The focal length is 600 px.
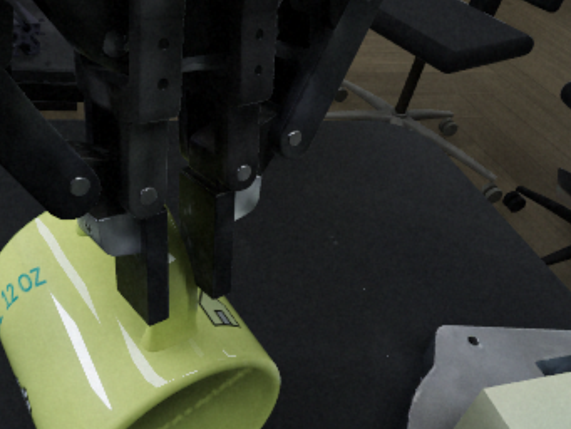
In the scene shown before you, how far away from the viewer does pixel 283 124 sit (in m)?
0.17

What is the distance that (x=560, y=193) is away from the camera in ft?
5.19

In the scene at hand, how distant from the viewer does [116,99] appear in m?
0.14

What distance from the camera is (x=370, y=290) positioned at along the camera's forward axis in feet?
1.33

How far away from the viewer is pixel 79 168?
13.2 cm

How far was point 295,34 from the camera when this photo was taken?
0.18 m

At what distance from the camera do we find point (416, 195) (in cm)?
50.6

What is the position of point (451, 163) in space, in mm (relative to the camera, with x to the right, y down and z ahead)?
(151, -51, 560)

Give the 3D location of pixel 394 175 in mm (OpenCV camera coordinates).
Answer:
(91, -38, 522)

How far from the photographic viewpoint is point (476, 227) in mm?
492

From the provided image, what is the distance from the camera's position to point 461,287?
1.417ft
